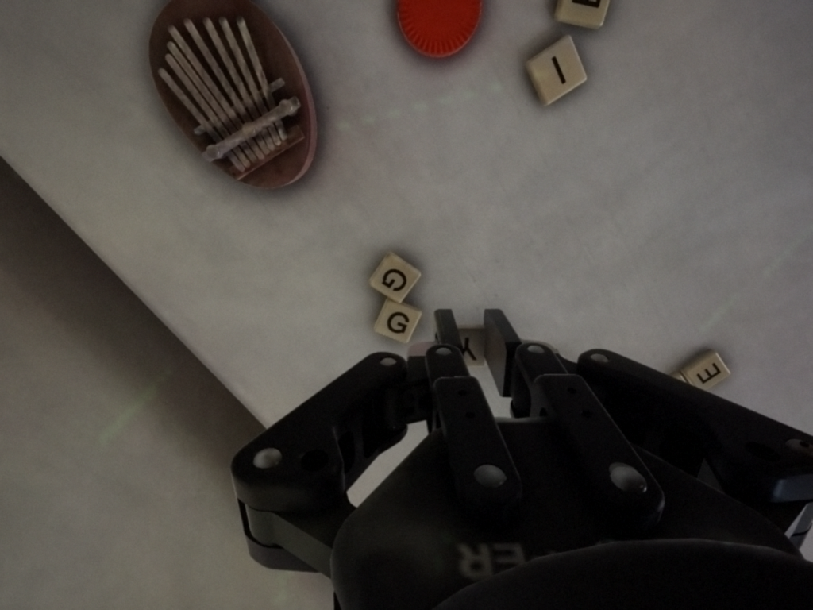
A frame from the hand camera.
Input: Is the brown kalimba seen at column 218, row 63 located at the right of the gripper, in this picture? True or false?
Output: false
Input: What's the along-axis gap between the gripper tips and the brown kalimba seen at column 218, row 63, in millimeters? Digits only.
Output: 13
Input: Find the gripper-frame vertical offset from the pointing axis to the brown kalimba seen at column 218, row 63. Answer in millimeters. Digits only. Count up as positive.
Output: 104
